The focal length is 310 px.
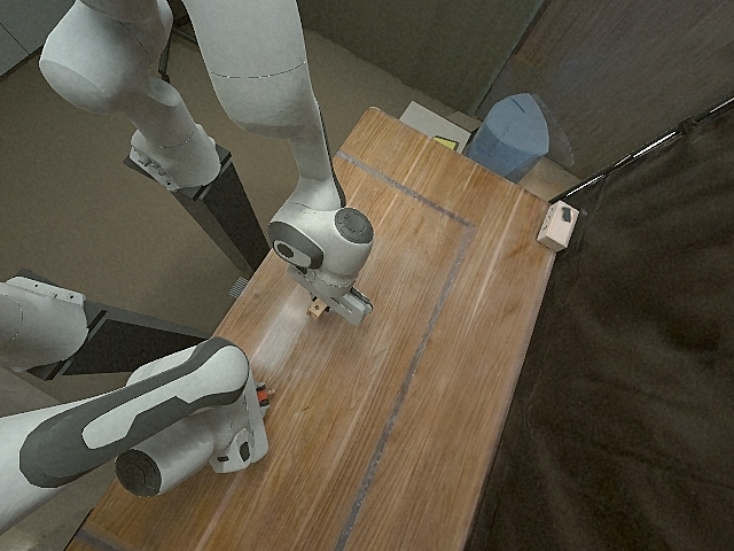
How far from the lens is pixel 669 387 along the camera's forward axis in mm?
484

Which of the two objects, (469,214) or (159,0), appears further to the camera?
(469,214)

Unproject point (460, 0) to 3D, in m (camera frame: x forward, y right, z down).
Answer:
(1.601, 0.490, -1.439)

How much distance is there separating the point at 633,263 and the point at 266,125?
0.795 meters

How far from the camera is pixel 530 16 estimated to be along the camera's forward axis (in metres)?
1.542

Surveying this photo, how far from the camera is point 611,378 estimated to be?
580 mm

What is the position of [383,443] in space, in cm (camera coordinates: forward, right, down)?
(72.2, 3.9, 39.7)

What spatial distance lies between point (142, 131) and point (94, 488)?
1.179 meters

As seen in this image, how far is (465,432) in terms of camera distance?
2.482ft

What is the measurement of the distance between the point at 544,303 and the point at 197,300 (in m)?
1.548

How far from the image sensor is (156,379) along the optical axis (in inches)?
13.94

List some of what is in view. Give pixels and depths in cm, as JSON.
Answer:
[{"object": "white box", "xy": [560, 216], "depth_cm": 91.8}]

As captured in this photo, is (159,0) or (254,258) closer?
(159,0)

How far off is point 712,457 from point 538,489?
0.297m

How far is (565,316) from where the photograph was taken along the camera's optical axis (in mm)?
790

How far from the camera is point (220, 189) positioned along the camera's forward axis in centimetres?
87.8

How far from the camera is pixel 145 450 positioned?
38.9cm
